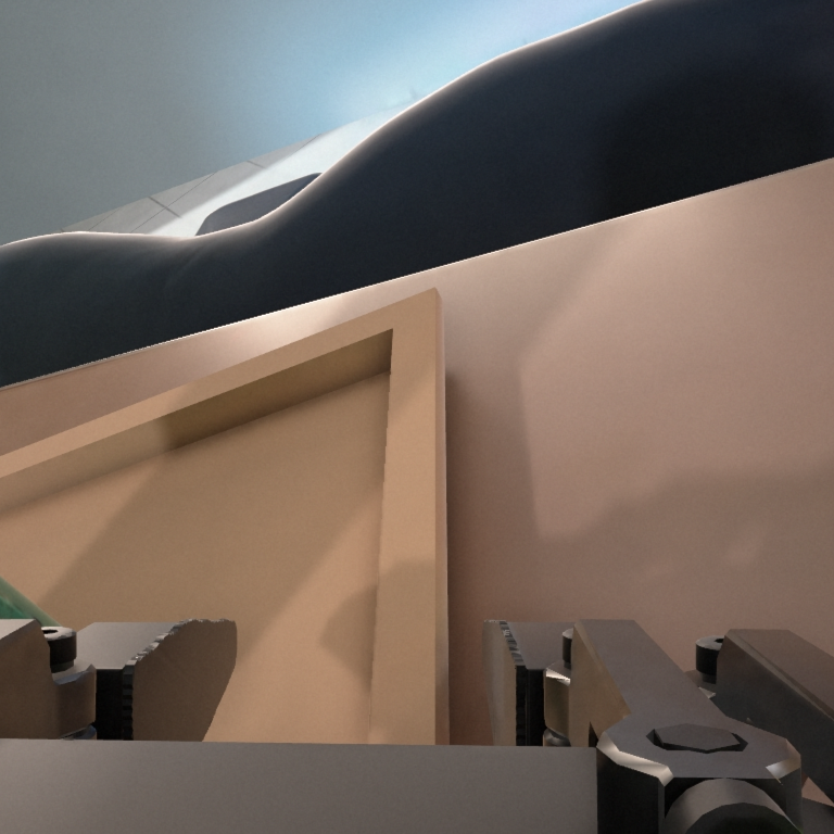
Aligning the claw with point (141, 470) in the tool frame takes 6.2 centimeters left and 2.6 centimeters up.
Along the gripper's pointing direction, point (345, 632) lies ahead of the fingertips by 1.2 centimeters.
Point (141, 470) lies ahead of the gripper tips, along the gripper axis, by 8.6 centimeters.
